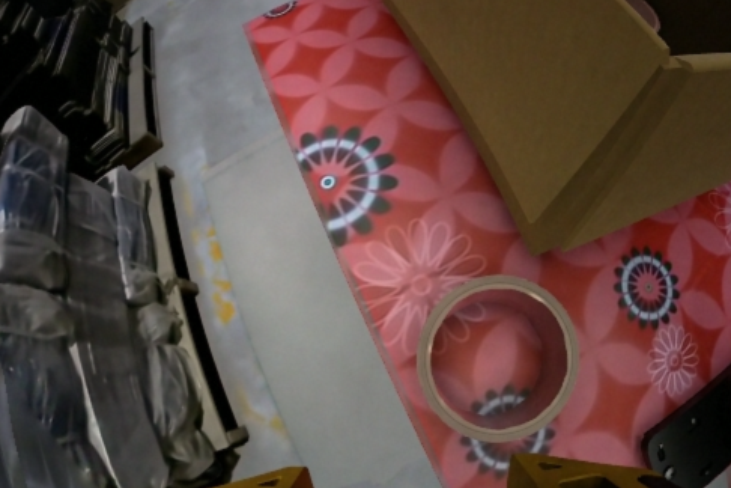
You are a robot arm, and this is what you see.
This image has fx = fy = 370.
Query: By how much, and which way, is the surface at [549, 50] off to the side of the gripper?
(1) 45 mm left (2) 45 mm right
Result: (2)
Query: how far to strafe and how far to raise or lower to aim at the surface at [679, 446]
(1) 197 mm left, 90 mm down (2) 197 mm right, 90 mm down (3) 197 mm right, 90 mm up (4) 197 mm left, 90 mm up
Result: (2)
Query: How far is the surface at [430, 288] from where the picture was taken?
(1) 247 mm (2) 166 mm (3) 368 mm
Result: (1)
Query: Within 50 mm, is the end effector aimed at the surface at [430, 288]?
(1) No (2) Yes
Result: (2)
Query: How much up-down offset separates the surface at [549, 50] from the TCP's approach line in the tool frame?
(1) 115 mm down (2) 115 mm up
Result: (2)
Query: How far does the surface at [679, 446] lie from the point of view of this shot?
(1) 193 mm (2) 107 mm
Result: (1)
